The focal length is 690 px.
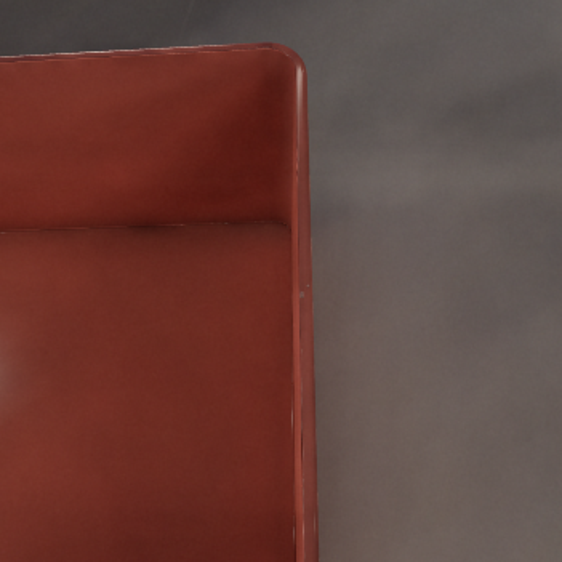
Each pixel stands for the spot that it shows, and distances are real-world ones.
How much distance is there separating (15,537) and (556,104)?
0.873ft

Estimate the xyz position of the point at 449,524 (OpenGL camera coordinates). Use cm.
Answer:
(5.6, -8.0, -23.8)

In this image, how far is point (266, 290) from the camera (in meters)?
0.268

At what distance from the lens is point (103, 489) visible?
0.812 ft

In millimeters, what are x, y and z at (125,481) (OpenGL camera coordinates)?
(-54, -69, -248)

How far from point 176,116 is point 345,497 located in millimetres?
140

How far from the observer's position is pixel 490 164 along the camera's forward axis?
0.281 meters

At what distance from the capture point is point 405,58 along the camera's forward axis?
0.990 feet

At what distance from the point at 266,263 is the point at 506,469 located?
0.112 m

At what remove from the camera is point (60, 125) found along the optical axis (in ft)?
0.717

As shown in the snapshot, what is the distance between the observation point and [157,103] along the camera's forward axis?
0.208 metres

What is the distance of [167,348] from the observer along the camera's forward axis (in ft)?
0.862

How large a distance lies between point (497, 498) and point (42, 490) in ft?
0.513

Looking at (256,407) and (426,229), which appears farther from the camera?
(426,229)

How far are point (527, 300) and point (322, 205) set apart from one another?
86mm

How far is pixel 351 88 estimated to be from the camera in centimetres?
29.9

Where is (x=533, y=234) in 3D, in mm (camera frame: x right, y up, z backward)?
(98, 18, -270)

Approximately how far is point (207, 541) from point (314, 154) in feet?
0.504

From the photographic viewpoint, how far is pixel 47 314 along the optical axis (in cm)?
27.1
